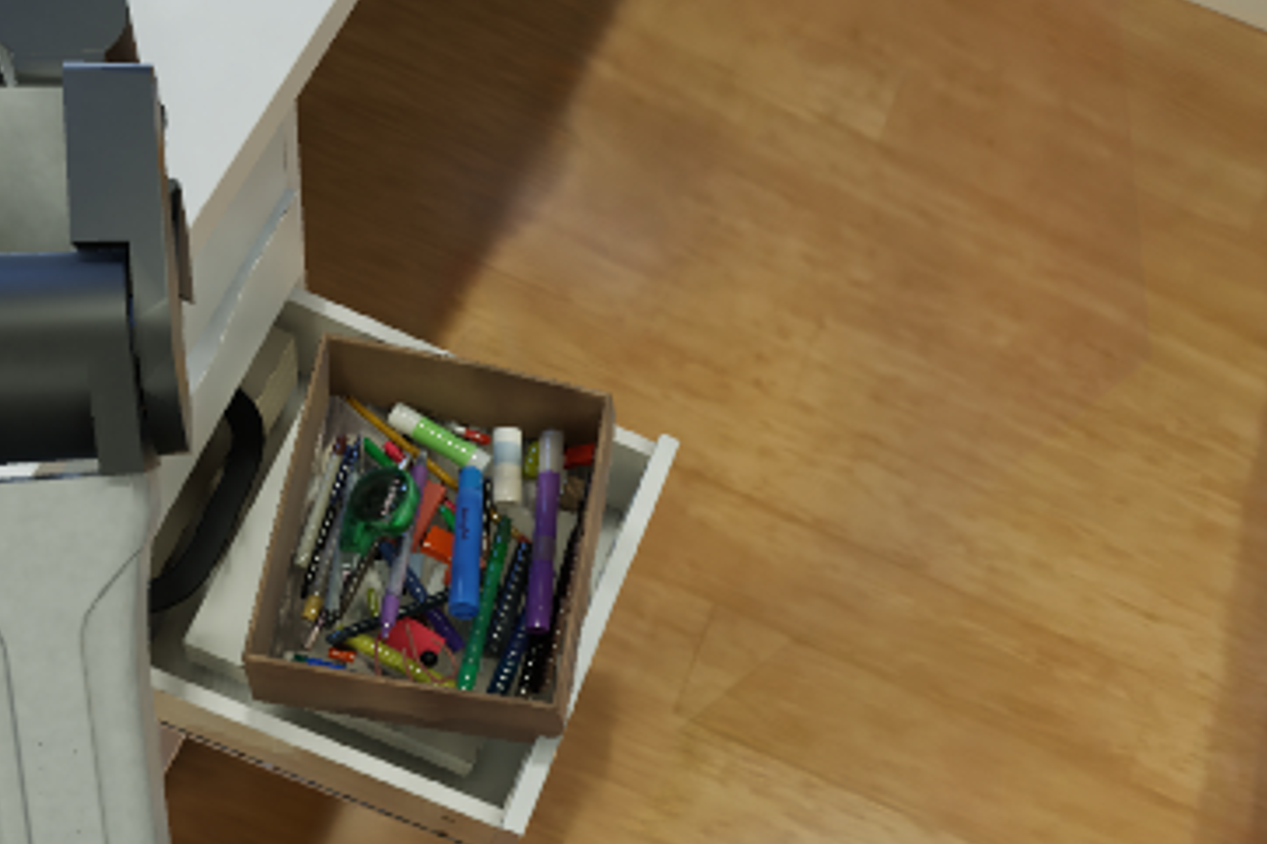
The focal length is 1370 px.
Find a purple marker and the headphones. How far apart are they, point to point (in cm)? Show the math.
Purple marker: at (540, 621), depth ≈ 94.8 cm
Headphones: at (215, 527), depth ≈ 99.7 cm
Gap in the image plane ≈ 25.1 cm
Depth gap = 99.7 - 94.8 = 4.9 cm
Distance = √(gap in the image plane² + depth gap²) = √(25.1² + 4.9²) = 25.6 cm
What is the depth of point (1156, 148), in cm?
190.3
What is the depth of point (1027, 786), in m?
1.542
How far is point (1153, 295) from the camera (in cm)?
181.6
